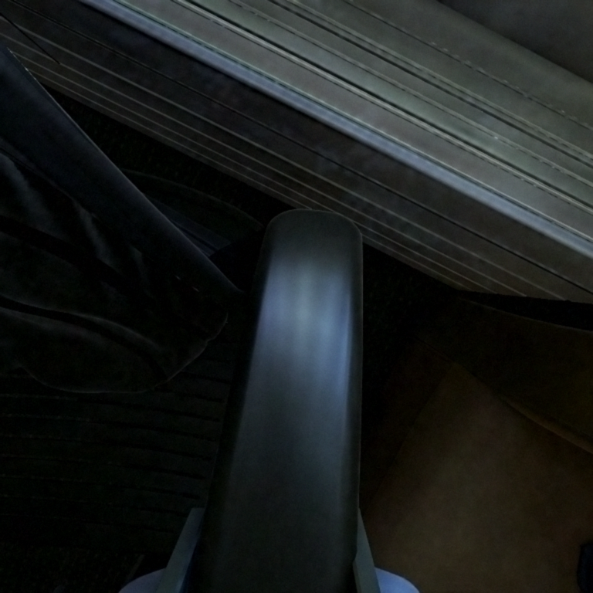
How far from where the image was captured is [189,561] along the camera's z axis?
10.2 centimetres

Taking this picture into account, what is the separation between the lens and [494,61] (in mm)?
273

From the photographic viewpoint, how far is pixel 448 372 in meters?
0.56

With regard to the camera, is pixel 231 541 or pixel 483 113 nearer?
pixel 231 541

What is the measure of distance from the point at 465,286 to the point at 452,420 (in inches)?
10.31

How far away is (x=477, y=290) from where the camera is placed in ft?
2.04

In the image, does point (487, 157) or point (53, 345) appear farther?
point (53, 345)

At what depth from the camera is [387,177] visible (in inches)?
12.38

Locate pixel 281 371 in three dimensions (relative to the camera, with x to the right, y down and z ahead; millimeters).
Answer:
(-6, 28, 126)

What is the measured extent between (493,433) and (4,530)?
66.0 cm

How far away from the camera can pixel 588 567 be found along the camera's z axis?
0.43 metres

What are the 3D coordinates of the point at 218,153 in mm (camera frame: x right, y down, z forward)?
(-130, -238, 558)

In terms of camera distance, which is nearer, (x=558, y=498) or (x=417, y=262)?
(x=558, y=498)

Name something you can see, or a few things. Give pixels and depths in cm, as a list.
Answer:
- black office chair (288,361): 12.8 cm

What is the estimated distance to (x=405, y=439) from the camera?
58.4 cm

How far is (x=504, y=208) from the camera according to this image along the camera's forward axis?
0.27 m

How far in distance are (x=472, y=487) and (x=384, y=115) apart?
47.2 cm

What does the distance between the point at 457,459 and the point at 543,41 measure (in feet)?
1.55
